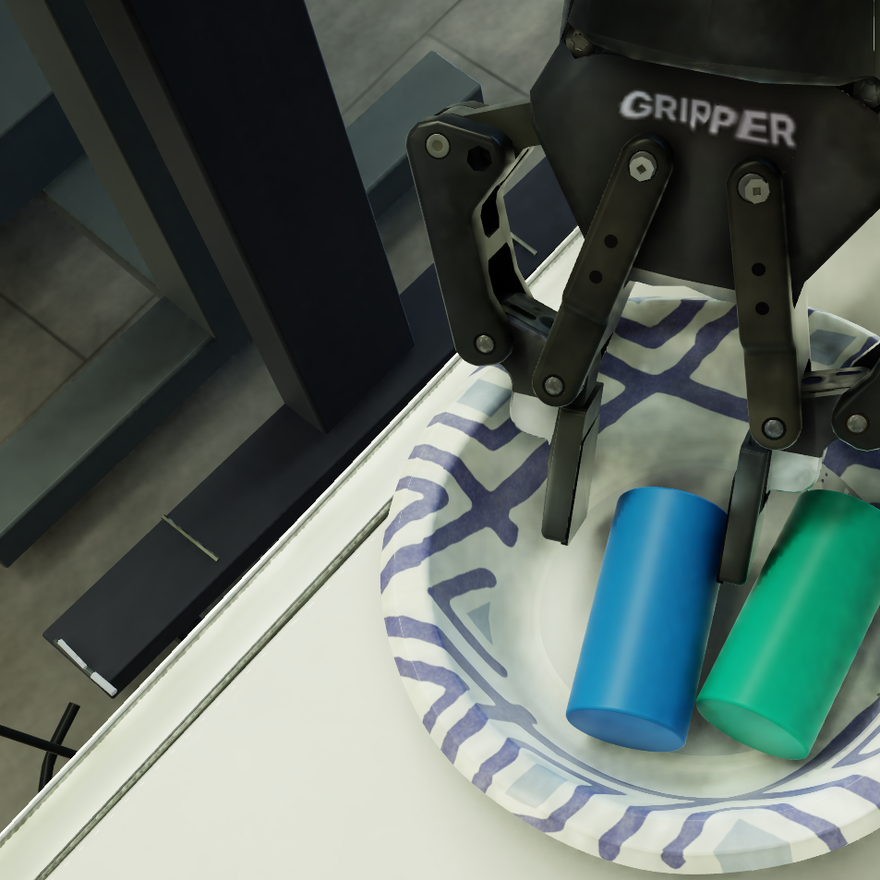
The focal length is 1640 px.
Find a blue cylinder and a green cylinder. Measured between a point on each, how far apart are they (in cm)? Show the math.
Blue cylinder: at (666, 620), depth ≈ 39.8 cm
Green cylinder: at (841, 537), depth ≈ 40.2 cm
Offset in the image plane ≈ 4.8 cm
Depth offset = 40.2 − 39.8 = 0.4 cm
Straight-line distance = √(offset in the image plane² + depth offset²) = √(4.8² + 0.4²) = 4.8 cm
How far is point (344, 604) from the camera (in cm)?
44.1
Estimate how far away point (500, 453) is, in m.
0.426
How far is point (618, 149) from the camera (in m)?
0.366
